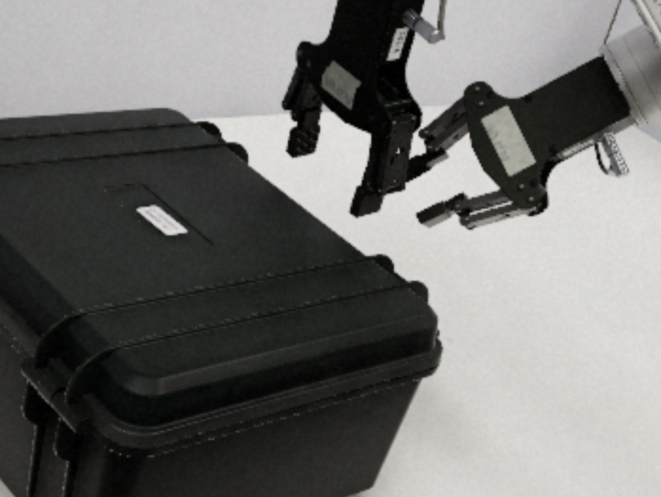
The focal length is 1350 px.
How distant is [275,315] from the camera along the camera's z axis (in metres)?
0.681

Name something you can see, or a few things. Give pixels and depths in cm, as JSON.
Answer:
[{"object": "black box", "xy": [74, 270], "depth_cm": 66.8}]

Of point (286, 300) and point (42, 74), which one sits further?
point (42, 74)

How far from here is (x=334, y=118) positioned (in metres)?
1.293

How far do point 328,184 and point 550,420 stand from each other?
331mm

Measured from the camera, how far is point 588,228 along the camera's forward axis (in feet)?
4.014

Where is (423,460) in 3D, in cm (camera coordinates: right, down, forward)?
(5.7, 13.0, 83.4)

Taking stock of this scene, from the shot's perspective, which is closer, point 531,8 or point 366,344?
point 366,344

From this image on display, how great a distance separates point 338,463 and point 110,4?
0.514 m

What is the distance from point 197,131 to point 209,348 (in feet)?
0.819

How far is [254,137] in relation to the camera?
1.201m

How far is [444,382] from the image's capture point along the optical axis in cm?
92.1

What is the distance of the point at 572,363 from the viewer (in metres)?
0.993

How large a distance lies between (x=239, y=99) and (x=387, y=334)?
577mm

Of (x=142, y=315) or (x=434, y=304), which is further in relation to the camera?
(x=434, y=304)

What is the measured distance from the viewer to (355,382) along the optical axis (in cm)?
69.1

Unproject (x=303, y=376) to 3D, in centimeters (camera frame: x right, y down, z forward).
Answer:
(-1.3, 6.3, 66.8)

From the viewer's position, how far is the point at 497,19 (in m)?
1.402
